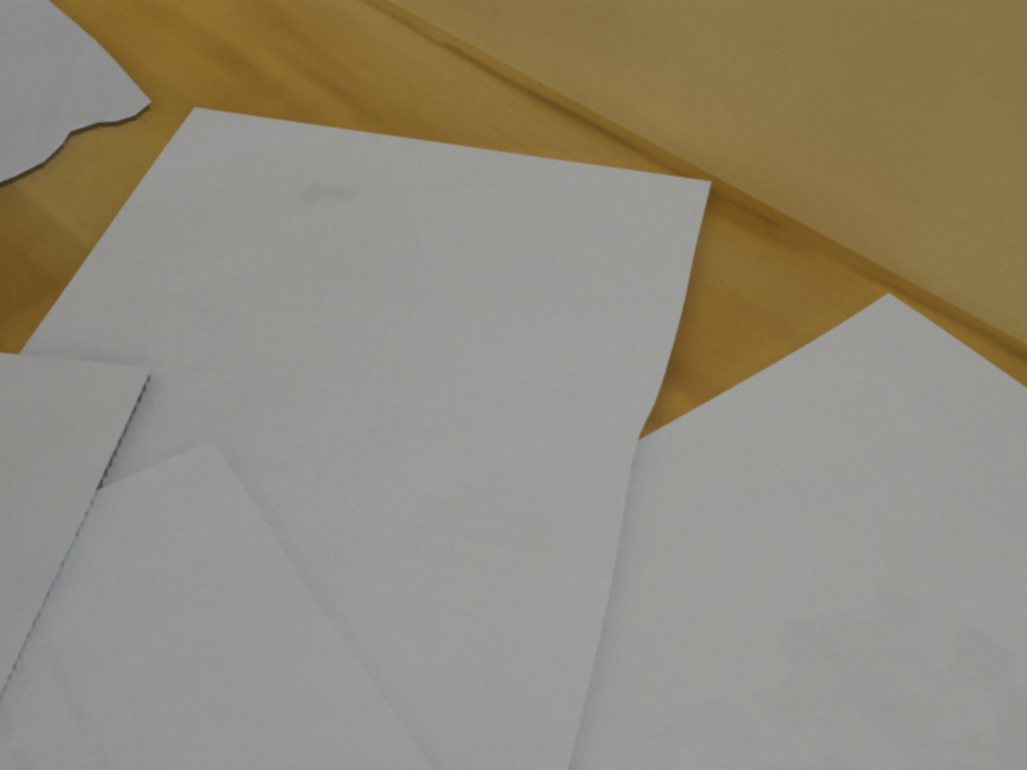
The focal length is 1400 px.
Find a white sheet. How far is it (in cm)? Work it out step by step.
Position in the image: (411, 444)
Edge pixels: (28, 340), (627, 489)
Size in pixels = sqrt((627 - 28)**2 + (489 - 340)**2) = 617 px
Actual size ~ 20.7 cm
Distance = focal length * actual size / size in pixels = 1400 * 20.7 / 617 = 47.0 cm
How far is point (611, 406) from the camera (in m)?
0.446
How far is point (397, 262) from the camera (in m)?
0.497
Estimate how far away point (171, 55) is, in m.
0.595
